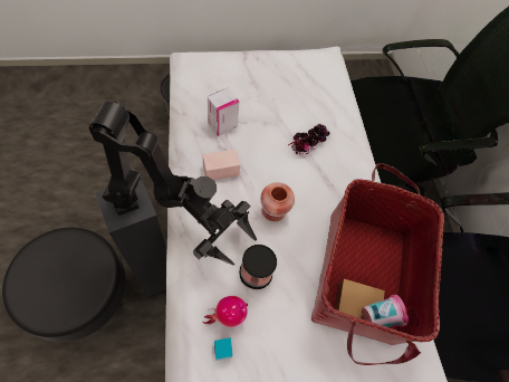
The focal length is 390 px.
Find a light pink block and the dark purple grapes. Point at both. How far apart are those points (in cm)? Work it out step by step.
Light pink block: at (215, 170), depth ≈ 113.5 cm
Dark purple grapes: at (310, 140), depth ≈ 124.9 cm
Gap across the image ≈ 32.0 cm
Depth gap = 124.9 − 113.5 = 11.4 cm
Total distance = √(gap across the image² + depth gap²) = √(32.0² + 11.4²) = 34.0 cm
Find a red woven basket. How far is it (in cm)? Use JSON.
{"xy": [383, 228], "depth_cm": 112.9}
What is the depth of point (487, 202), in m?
1.28
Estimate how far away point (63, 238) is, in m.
1.60
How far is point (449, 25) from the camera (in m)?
1.92
